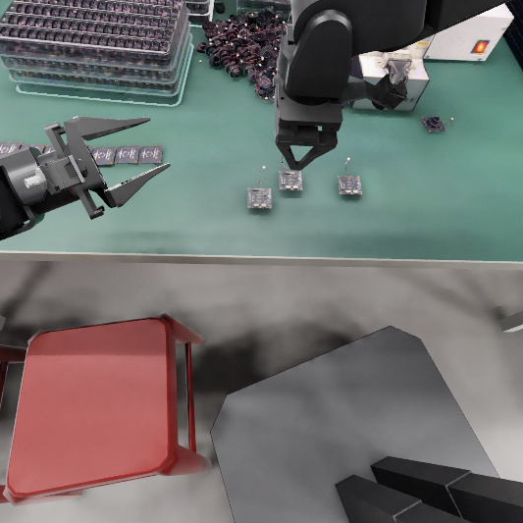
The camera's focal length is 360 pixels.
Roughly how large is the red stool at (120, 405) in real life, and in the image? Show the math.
Actual span ≈ 39.4 cm
Endpoints: (14, 420), (193, 396)
Span in pixels = √((193 − 14)² + (420 − 396)²) = 181 px
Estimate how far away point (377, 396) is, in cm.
92.5
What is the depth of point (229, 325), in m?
1.23
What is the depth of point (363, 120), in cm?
71.0
